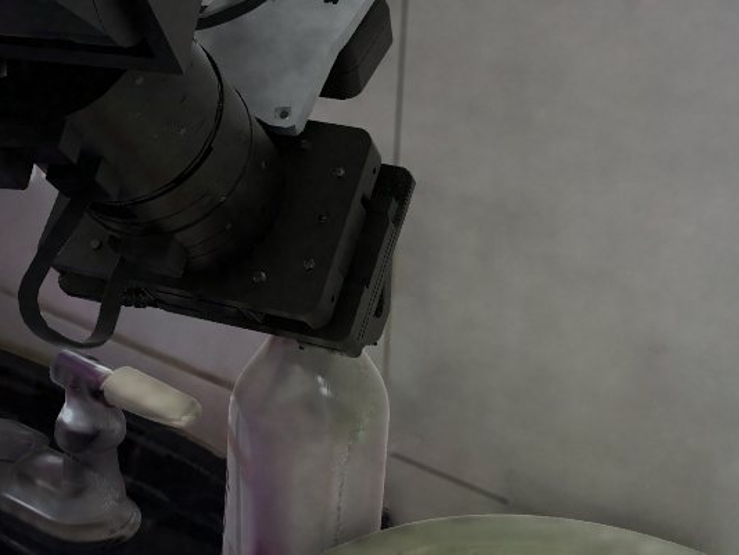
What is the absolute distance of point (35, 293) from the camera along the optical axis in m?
0.378

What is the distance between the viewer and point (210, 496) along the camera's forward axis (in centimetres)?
71.4

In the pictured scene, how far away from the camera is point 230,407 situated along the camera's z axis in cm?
57.9

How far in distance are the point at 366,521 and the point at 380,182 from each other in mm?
162

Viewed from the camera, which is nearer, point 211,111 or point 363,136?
point 211,111

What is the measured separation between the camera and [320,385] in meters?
0.558

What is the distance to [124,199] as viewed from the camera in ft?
1.325

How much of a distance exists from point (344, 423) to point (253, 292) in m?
0.124

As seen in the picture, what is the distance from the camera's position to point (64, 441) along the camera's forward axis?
0.685 m

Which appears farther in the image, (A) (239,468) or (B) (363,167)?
(A) (239,468)

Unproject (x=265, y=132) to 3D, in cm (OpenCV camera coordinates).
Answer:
(-3.4, -4.7, 47.0)

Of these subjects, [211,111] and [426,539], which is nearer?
[211,111]

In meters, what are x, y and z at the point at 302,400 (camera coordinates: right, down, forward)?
(-0.026, 0.047, 0.557)

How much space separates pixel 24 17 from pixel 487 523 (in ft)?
1.109

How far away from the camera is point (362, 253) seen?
1.531ft

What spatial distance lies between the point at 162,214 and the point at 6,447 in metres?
0.328

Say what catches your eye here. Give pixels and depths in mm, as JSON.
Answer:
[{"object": "tap handle", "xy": [74, 371], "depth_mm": 680}, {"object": "grey tap", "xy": [20, 466], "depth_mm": 710}]

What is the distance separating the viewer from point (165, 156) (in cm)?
39.4
